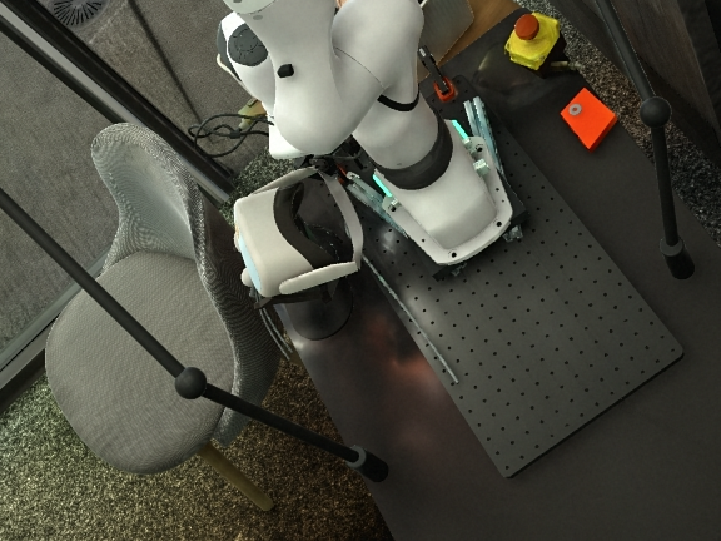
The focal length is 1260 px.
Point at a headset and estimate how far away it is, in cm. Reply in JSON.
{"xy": [274, 208], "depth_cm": 185.5}
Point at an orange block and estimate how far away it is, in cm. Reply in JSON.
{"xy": [593, 110], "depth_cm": 191.4}
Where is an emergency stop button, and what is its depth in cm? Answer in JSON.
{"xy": [543, 43], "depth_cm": 192.9}
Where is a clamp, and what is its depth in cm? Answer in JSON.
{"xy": [424, 54], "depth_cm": 205.3}
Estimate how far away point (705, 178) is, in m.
2.681
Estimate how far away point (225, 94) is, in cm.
335.7
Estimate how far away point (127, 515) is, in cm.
298.4
